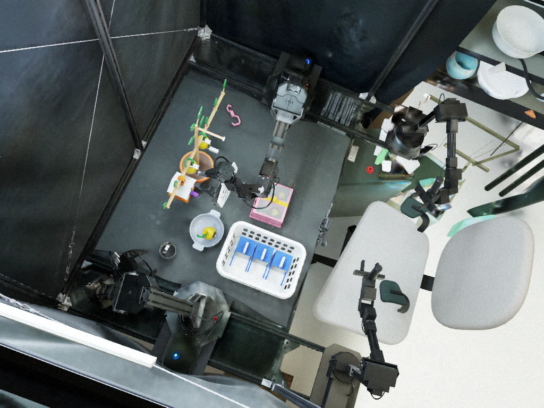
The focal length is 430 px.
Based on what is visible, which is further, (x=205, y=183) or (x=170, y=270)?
(x=205, y=183)

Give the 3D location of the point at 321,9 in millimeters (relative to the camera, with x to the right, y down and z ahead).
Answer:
(183, -727, 1619)

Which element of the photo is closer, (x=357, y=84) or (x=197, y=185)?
(x=197, y=185)

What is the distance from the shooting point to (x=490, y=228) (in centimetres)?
171.5

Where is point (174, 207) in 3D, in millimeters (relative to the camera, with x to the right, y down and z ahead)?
(-357, 15, 1590)

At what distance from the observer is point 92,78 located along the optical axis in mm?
1063

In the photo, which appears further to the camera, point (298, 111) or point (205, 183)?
point (205, 183)

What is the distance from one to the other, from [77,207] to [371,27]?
1.133 m

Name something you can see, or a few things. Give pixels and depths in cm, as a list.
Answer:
- blue box (241, 249): 150.3 cm
- tree (200, 155): 160.5 cm
- white bowl (519, 23): 181.8 cm

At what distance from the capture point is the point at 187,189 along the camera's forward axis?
1443mm

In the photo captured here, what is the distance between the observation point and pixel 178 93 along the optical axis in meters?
1.733

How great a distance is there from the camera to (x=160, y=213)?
1576 millimetres

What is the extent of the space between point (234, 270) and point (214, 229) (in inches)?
6.58

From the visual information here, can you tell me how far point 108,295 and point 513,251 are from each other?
1358mm

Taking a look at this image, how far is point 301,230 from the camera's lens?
1640mm

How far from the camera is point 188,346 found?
1.385 meters

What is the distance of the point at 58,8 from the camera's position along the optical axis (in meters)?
0.822

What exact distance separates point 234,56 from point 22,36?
1.157 m
